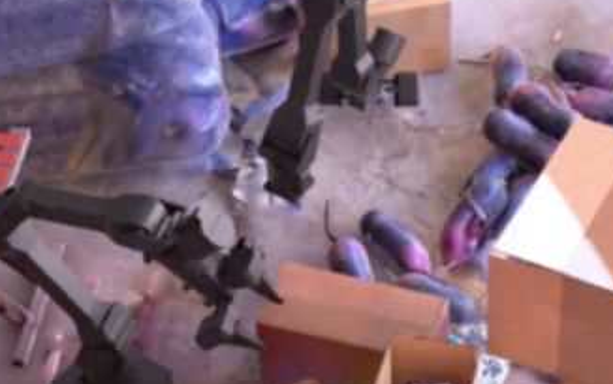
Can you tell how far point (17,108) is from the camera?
about 3.51 meters
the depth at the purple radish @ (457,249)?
about 3.47 meters
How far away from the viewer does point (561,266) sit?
about 2.68 meters
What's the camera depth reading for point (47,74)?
about 3.52 meters
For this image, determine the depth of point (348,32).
about 3.44 meters
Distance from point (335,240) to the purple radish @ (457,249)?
about 0.21 meters
